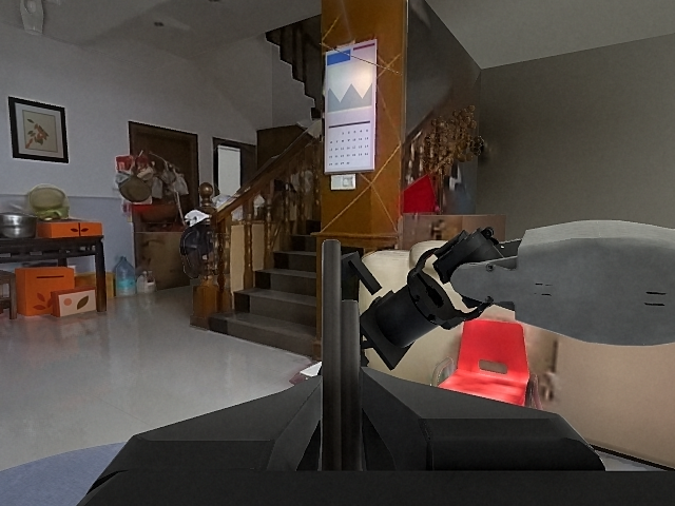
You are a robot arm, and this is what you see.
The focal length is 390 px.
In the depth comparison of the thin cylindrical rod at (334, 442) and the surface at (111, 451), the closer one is the thin cylindrical rod at (334, 442).
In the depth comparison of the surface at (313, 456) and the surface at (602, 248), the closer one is the surface at (313, 456).
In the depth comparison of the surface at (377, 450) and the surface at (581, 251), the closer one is the surface at (377, 450).
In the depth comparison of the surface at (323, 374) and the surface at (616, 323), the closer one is the surface at (323, 374).
